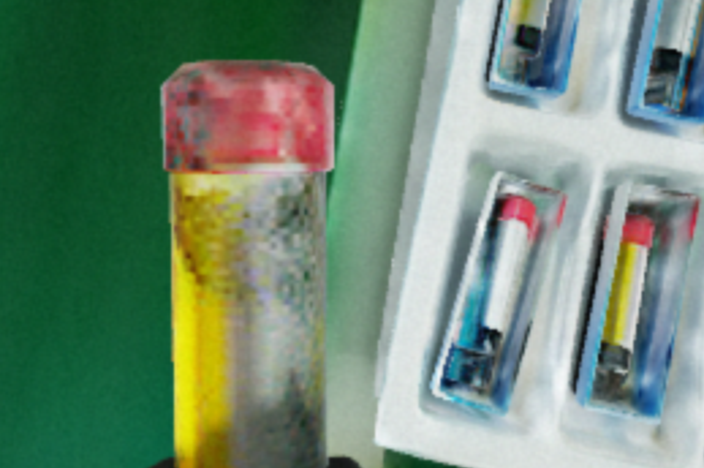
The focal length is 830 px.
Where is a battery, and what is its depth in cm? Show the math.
Position in the image: (251, 330)
Edge pixels: (173, 334), (325, 334)
Span in pixels = 325 - 173 = 152 px
Real span ≈ 1.5 cm
Depth = focal length * real span / span in pixels = 830 * 1.5 / 152 = 8.2 cm
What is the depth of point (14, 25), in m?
0.38
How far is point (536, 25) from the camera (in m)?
0.30
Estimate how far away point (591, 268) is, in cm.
30.5
